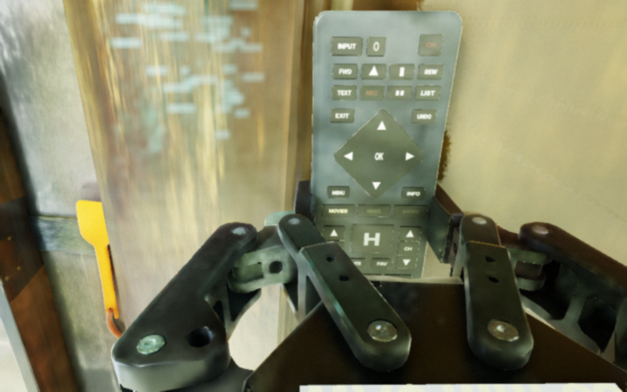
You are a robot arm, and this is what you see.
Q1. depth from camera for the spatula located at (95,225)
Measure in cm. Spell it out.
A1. fifty-eight centimetres

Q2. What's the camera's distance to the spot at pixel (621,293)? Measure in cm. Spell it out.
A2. nine centimetres

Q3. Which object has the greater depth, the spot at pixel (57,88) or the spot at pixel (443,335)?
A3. the spot at pixel (57,88)

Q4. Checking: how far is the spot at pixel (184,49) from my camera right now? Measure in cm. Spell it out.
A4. twenty-one centimetres

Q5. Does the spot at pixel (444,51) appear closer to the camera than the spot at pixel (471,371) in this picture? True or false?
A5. false

